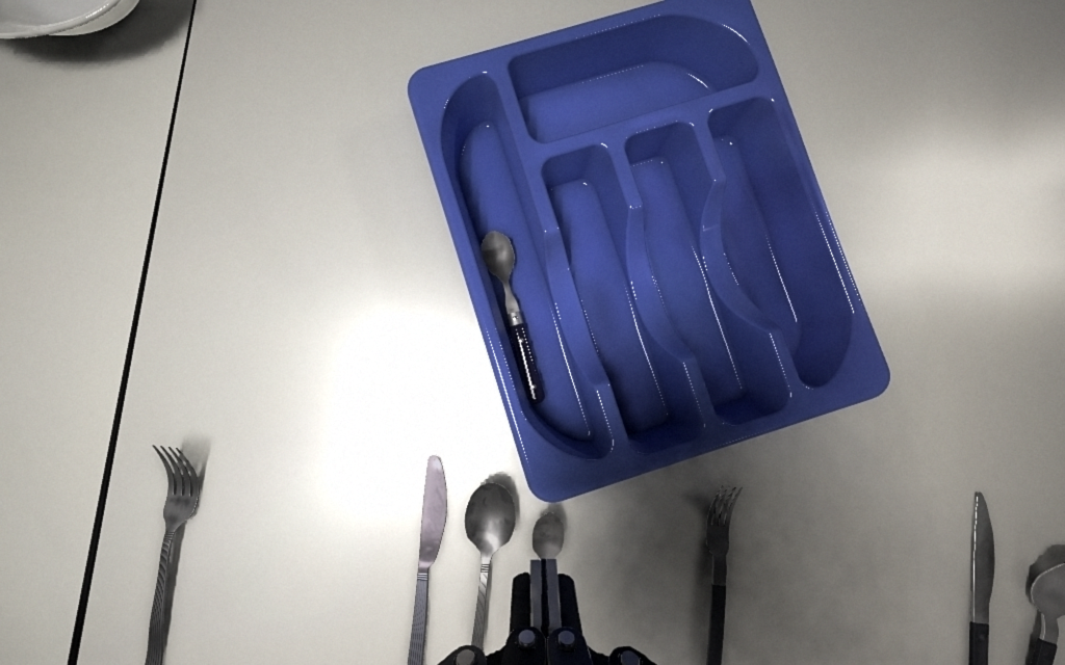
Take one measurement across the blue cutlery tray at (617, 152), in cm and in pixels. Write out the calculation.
True span: about 34.1 cm
Edge pixels: (576, 24), (715, 449)
Span in the image = sqrt((715 - 576)^2 + (449 - 24)^2) = 447 px
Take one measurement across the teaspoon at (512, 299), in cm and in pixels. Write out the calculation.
True span: about 14.8 cm
Edge pixels: (491, 231), (543, 399)
Span in the image = sqrt((543 - 491)^2 + (399 - 231)^2) = 176 px
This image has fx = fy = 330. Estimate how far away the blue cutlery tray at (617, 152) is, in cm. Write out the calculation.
Distance from the camera = focal length * true span / span in the image = 330 * 34.1 / 447 = 25.2 cm
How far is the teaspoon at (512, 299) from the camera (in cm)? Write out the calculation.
Distance from the camera = focal length * true span / span in the image = 330 * 14.8 / 176 = 27.8 cm
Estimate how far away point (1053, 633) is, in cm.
27.2
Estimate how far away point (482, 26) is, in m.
0.306
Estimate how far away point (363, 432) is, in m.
0.281
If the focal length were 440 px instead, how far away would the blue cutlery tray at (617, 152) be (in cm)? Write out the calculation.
Distance from the camera = focal length * true span / span in the image = 440 * 34.1 / 447 = 33.6 cm
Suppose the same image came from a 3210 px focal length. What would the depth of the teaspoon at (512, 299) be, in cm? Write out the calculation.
Distance from the camera = focal length * true span / span in the image = 3210 * 14.8 / 176 = 269.9 cm
